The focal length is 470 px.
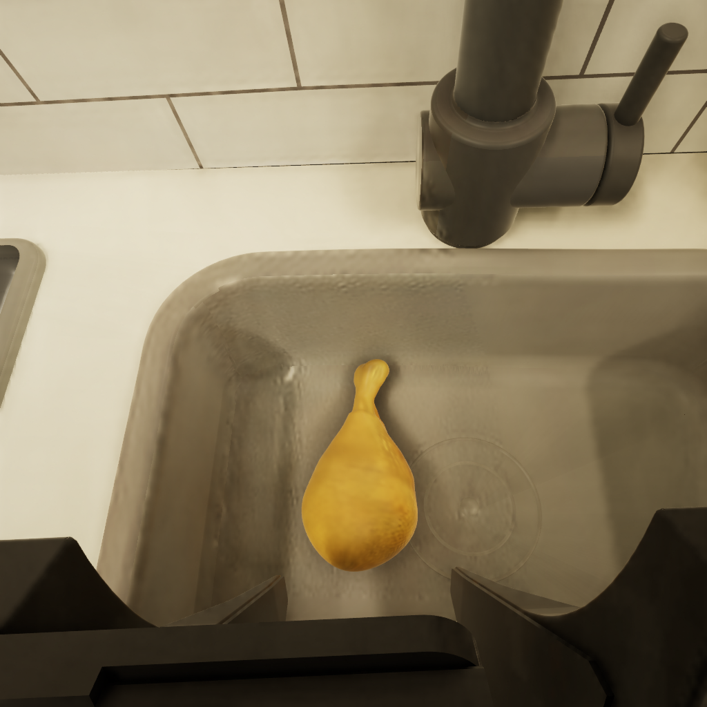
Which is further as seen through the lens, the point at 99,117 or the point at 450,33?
the point at 99,117

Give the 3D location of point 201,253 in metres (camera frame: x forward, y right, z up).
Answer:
(0.189, -0.061, 0.040)

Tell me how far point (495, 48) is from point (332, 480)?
147 millimetres

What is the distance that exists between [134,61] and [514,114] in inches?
5.07

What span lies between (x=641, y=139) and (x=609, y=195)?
1.8cm

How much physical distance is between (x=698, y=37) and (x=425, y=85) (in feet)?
0.284

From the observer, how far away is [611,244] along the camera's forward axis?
0.585 ft

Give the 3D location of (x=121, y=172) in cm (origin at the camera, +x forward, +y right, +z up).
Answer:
(20.9, -10.3, 8.1)

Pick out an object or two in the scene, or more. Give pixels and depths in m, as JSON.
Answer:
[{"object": "chicken leg", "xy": [370, 517], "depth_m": 0.169}, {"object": "tap lever", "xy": [626, 146], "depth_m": 0.144}, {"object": "tap spout", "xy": [494, 93], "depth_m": 0.126}]

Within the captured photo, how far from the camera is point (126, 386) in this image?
0.552 feet

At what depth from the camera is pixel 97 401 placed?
6.57 inches

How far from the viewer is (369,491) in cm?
17.5

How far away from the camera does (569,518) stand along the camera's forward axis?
0.203m

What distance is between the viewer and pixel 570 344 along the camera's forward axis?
8.31 inches

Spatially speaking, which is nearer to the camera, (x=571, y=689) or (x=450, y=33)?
(x=571, y=689)

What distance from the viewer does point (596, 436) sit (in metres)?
0.216

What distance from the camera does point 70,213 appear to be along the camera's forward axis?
0.202 meters

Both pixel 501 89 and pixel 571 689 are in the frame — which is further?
pixel 501 89
